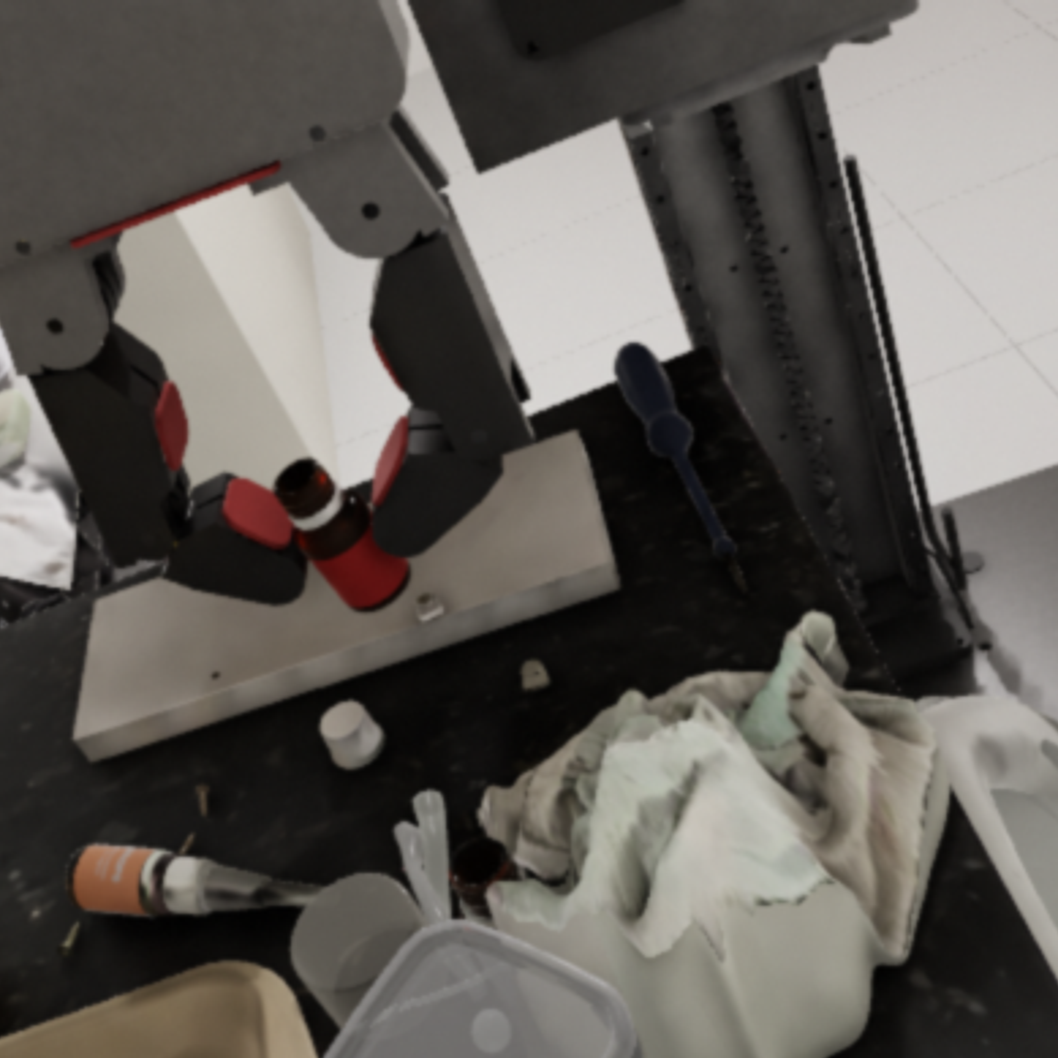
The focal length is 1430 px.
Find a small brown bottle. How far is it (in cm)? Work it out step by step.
Location: (376, 575)
Edge pixels: (287, 468), (393, 600)
Size in pixels = √((393 − 287)² + (600 − 468)²) = 169 px
Real size ≈ 6.9 cm
Depth = focal length × real size ÷ size in pixels = 1430 × 6.9 ÷ 169 = 58.4 cm
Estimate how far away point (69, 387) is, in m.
0.52
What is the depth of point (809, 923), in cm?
41.5
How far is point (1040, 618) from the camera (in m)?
1.30
